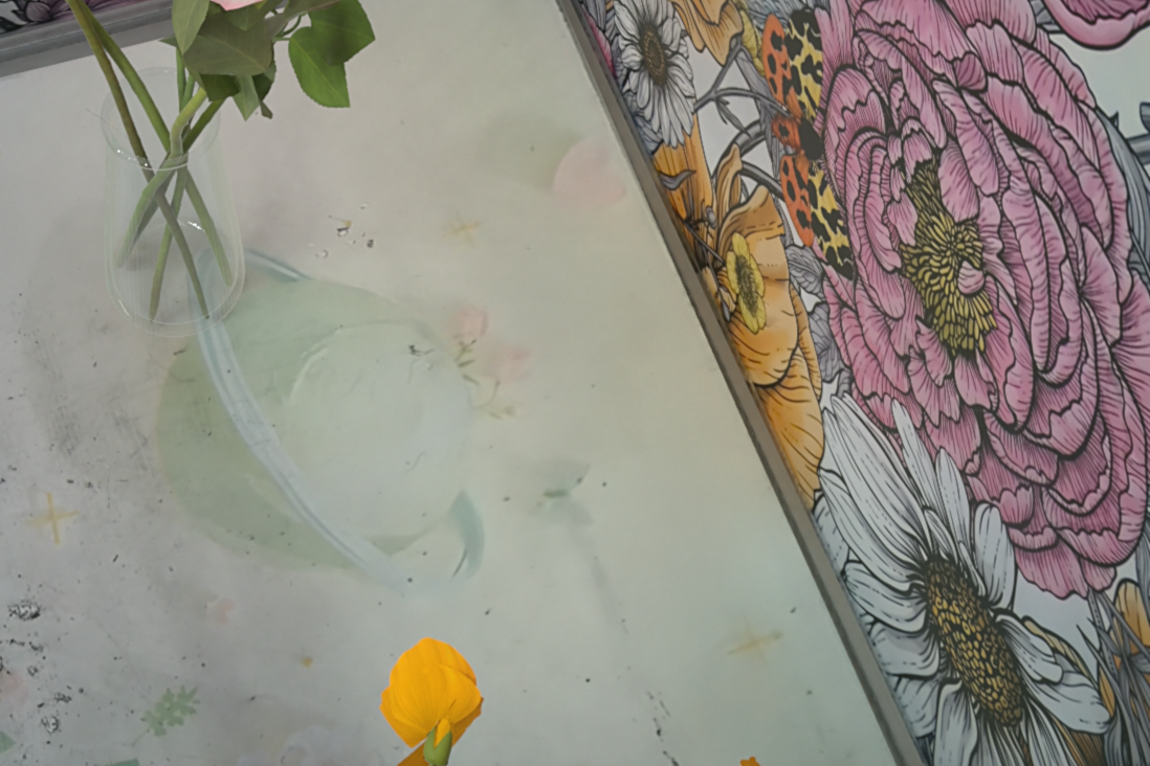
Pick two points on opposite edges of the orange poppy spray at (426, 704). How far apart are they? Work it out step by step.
Actual size ≈ 5.0 cm
Edges: (403, 741), (460, 654)
Size in pixels = √((460 − 403)² + (741 − 654)²) = 104 px
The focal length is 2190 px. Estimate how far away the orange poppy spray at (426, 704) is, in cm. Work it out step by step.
Depth = focal length × actual size ÷ size in pixels = 2190 × 5.0 ÷ 104 = 105.3 cm
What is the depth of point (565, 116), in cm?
148.4
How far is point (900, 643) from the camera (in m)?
1.304
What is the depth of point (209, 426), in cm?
135.8
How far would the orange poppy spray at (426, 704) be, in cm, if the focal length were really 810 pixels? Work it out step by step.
Depth = focal length × actual size ÷ size in pixels = 810 × 5.0 ÷ 104 = 38.9 cm
